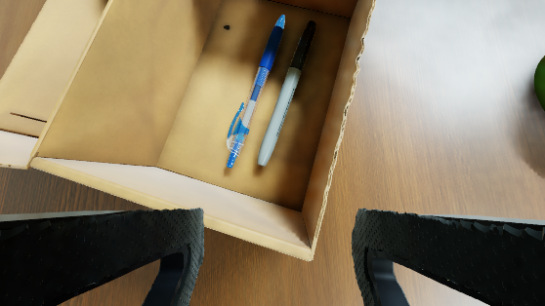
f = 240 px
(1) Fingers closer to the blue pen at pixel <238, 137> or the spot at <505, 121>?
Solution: The nearer one: the blue pen at pixel <238, 137>.
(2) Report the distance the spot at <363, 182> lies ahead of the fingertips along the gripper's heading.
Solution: Roughly 11.9 centimetres.
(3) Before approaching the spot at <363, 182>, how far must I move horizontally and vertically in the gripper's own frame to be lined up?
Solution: You'd move 6.9 centimetres right and 1.5 centimetres down.
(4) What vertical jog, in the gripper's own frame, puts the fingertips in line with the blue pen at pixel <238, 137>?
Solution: You'd move 2.1 centimetres up.
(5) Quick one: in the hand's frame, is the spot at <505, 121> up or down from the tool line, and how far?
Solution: The gripper should go 3.5 centimetres up.
